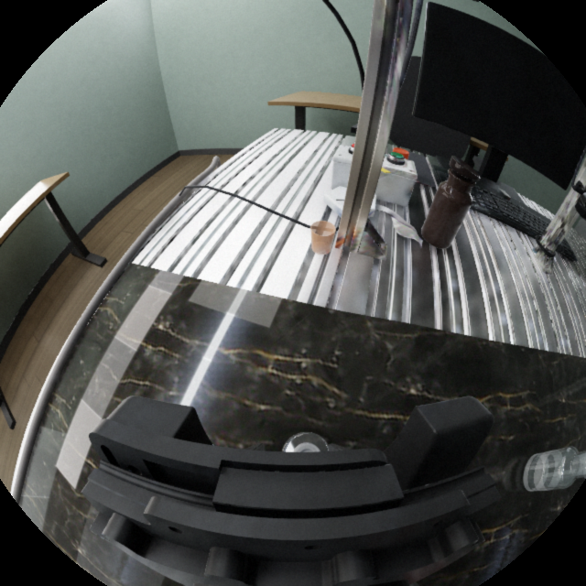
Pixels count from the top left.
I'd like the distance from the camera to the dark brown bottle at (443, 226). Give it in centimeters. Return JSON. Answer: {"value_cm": 26.3}
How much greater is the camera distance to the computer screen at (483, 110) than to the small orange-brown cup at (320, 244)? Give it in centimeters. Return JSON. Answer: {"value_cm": 5.2}
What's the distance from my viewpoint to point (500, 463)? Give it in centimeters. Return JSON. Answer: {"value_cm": 12.6}
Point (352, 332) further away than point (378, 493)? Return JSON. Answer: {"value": true}
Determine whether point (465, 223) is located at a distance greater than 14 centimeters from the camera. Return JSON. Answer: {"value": true}
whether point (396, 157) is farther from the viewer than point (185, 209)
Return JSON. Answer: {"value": false}
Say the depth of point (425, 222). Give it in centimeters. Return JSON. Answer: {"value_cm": 29.3}
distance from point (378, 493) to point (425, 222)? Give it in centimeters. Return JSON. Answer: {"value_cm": 34.5}
